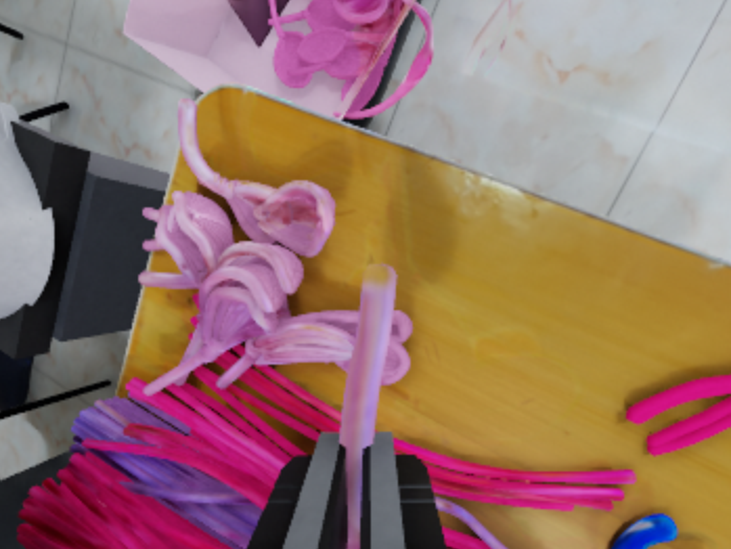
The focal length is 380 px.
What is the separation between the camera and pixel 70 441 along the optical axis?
3.274ft

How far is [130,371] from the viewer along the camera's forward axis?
0.952ft

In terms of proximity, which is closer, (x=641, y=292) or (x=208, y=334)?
(x=641, y=292)

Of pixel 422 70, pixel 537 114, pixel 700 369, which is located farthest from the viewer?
pixel 537 114

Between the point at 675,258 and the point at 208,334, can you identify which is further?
the point at 208,334

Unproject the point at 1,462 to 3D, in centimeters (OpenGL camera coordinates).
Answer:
(-106.6, -56.1, -109.5)

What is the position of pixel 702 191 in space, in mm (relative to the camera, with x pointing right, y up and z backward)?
(496, 115, -551)

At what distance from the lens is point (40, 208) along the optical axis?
0.281 meters

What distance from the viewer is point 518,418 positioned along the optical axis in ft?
0.655

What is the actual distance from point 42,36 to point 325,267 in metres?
1.164

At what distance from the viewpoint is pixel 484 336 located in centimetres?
20.5

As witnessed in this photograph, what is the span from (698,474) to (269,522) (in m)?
0.221

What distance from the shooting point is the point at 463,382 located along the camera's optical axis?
0.209 meters

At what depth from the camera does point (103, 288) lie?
335mm

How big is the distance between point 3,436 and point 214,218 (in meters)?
1.395

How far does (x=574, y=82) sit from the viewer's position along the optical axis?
23.89 inches

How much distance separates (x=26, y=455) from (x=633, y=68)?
65.32 inches
